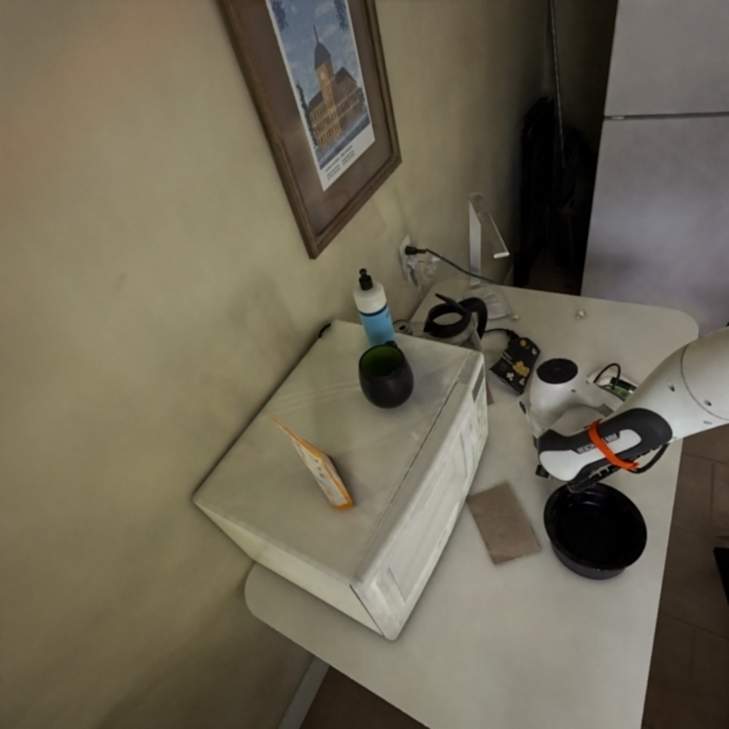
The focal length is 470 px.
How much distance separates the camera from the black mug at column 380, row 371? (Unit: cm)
96.4

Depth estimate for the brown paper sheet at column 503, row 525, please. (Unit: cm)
103.7

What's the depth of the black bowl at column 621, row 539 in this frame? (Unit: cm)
91.6

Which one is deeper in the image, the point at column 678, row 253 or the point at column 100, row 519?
point at column 678, row 253

